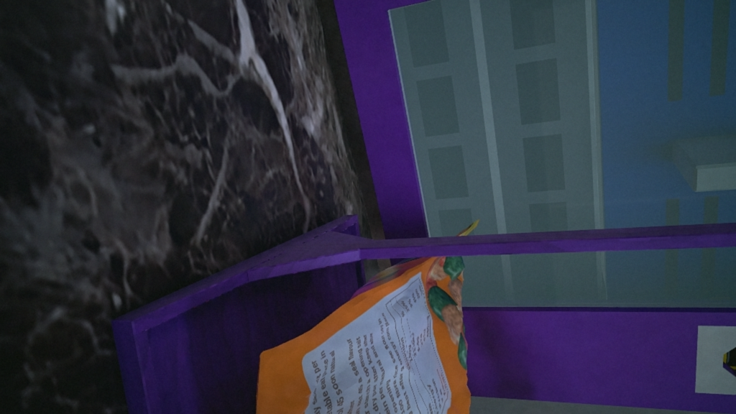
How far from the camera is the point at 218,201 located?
0.121m

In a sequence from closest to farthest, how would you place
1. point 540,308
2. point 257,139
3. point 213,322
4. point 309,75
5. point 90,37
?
point 90,37 < point 213,322 < point 257,139 < point 309,75 < point 540,308

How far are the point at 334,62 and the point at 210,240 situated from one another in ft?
0.328

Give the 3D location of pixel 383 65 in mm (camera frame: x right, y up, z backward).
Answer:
(6, 51, -176)

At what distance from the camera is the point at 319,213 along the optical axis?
0.565 ft

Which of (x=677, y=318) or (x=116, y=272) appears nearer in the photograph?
(x=116, y=272)

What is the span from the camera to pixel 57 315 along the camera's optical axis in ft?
0.265

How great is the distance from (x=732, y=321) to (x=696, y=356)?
0.064 feet

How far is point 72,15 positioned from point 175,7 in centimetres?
2.8

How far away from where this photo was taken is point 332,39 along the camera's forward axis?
0.612 ft

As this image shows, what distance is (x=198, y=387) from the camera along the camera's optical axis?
0.106 metres

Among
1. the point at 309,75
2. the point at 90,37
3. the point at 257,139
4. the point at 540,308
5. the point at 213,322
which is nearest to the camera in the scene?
the point at 90,37

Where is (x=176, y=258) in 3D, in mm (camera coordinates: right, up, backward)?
(-42, -11, -107)

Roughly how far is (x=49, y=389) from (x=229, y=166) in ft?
0.211

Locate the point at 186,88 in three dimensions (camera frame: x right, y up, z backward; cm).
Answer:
(-4.2, 2.8, -11.3)

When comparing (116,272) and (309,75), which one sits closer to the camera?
(116,272)

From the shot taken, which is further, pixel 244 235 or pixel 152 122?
pixel 244 235

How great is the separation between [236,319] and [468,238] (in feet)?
0.200

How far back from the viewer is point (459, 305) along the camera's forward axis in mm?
164

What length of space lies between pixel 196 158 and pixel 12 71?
0.139 feet

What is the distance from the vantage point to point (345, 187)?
195 millimetres

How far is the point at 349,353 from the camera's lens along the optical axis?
0.330 ft

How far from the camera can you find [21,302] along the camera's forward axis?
0.248 ft
